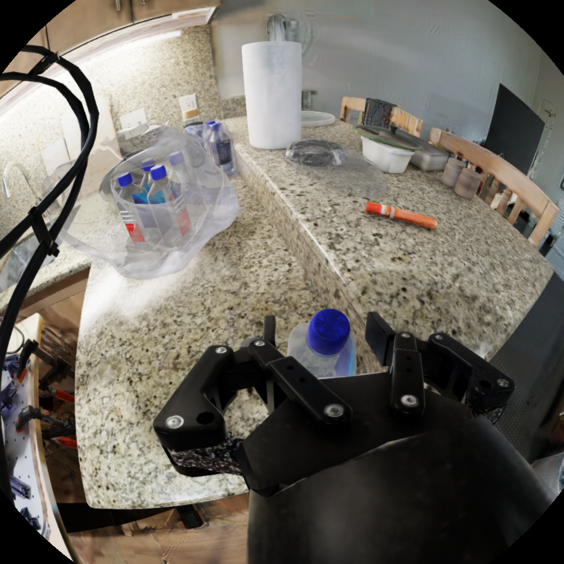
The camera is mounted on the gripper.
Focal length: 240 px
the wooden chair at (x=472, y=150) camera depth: 48.3 centimeters
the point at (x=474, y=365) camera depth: 7.9 centimeters
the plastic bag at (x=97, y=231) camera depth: 45.0 centimeters
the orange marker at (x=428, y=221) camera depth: 32.2 centimeters
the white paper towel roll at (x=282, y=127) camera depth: 51.2 centimeters
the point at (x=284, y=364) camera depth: 8.9 centimeters
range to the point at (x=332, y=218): 35.0 centimeters
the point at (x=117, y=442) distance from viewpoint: 23.8 centimeters
